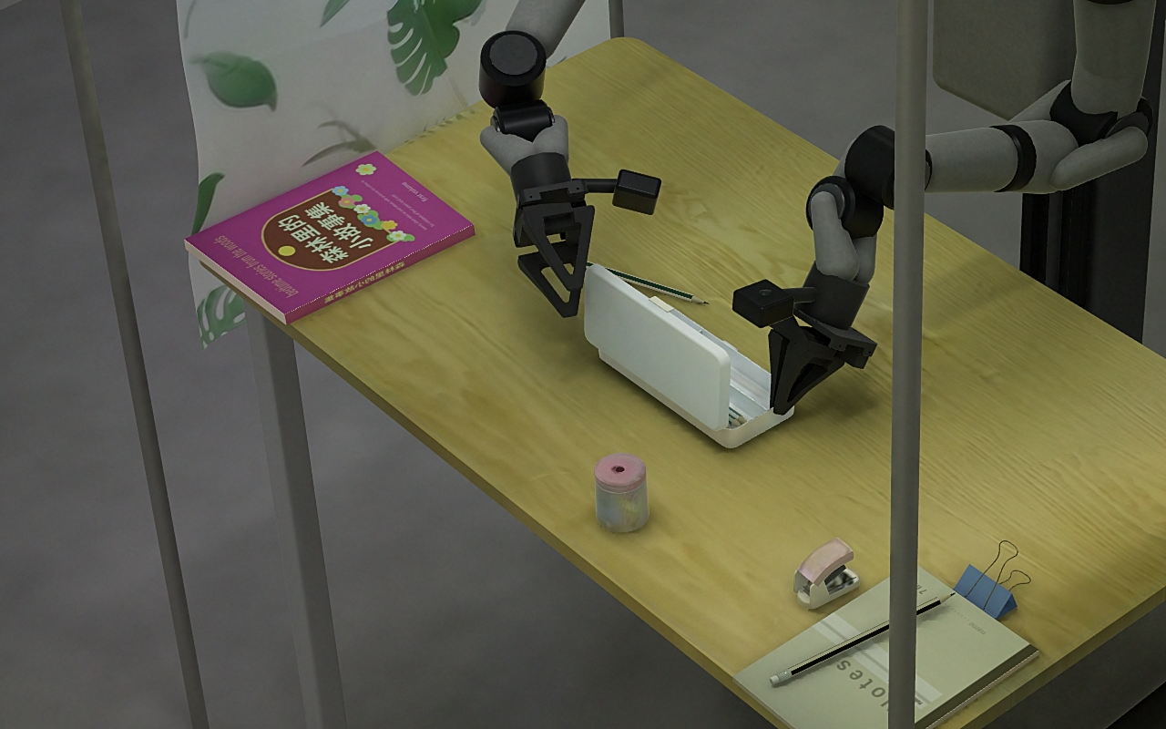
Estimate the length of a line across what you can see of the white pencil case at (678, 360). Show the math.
True size ≈ 22.3 cm
Endpoints: (584, 293), (771, 427)
Size in the image = √((771 - 584)² + (427 - 293)²) = 230 px
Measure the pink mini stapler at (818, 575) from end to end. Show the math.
True size ≈ 6.0 cm
Endpoints: (793, 589), (853, 558)
Size in the image = √((853 - 793)² + (589 - 558)²) = 68 px
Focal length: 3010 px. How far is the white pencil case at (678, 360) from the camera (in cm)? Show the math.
Depth = focal length × true size / size in the image = 3010 × 22.3 / 230 = 291.8 cm
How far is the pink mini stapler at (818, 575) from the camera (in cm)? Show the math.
Depth = focal length × true size / size in the image = 3010 × 6.0 / 68 = 265.6 cm
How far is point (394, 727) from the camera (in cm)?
360.7
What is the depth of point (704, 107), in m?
3.29
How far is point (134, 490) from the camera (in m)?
3.99
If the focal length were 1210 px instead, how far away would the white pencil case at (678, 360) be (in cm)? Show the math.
Depth = focal length × true size / size in the image = 1210 × 22.3 / 230 = 117.3 cm
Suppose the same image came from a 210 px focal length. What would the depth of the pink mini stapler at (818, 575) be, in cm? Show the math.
Depth = focal length × true size / size in the image = 210 × 6.0 / 68 = 18.5 cm
